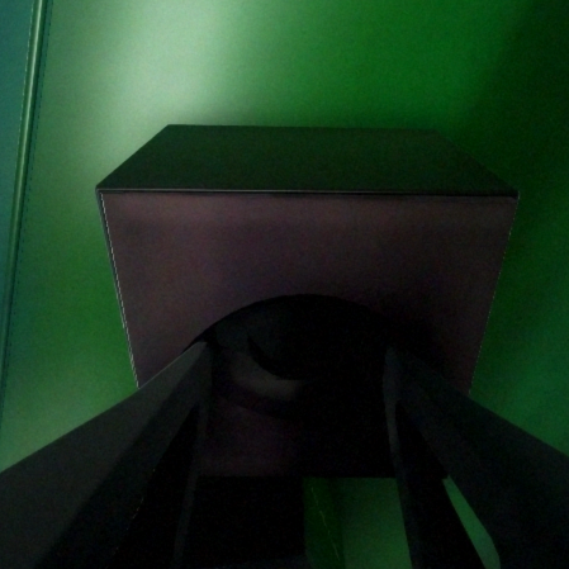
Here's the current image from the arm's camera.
Tell me how far the end effector's fingertips are from the spot at pixel (493, 43).
(A) 6.5 centimeters (B) 3.6 centimeters (C) 11.8 centimeters
Answer: (C) 11.8 centimeters
Straight-line distance, gripper fingertips to the spot at pixel (15, 423)?
(A) 9.5 centimeters (B) 18.2 centimeters
Answer: (B) 18.2 centimeters
